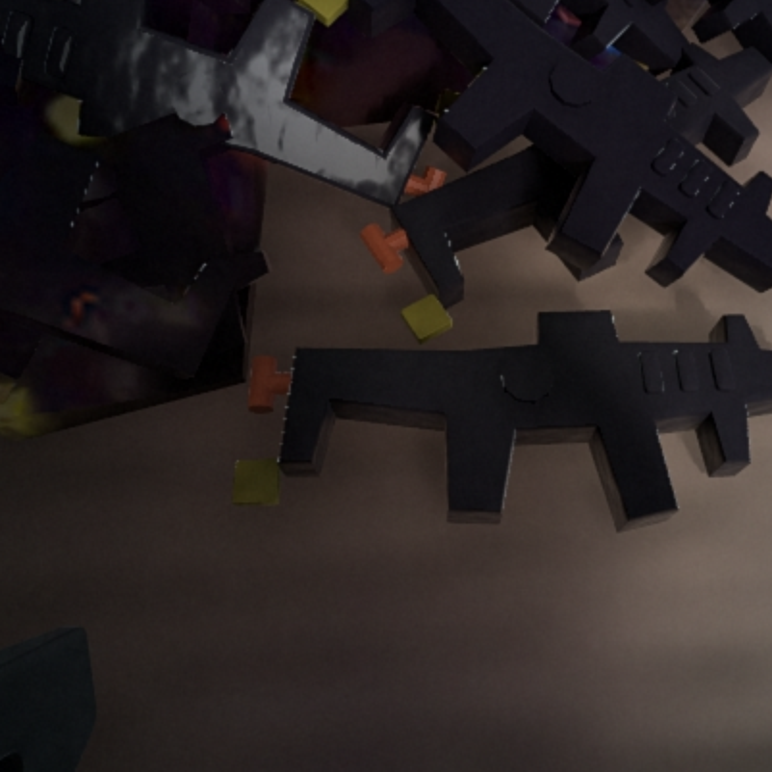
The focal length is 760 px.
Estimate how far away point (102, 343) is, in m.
0.14
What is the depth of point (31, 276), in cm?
13.0
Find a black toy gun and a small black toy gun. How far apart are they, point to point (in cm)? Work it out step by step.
Black toy gun: at (617, 178), depth: about 15.0 cm
Small black toy gun: at (601, 391), depth: about 14.5 cm
Offset across the image: about 4.2 cm
Depth offset = 15.0 - 14.5 = 0.5 cm
Total distance = sqrt(offset across the image^2 + depth offset^2) = sqrt(4.2^2 + 0.5^2) = 4.2 cm
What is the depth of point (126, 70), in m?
0.14
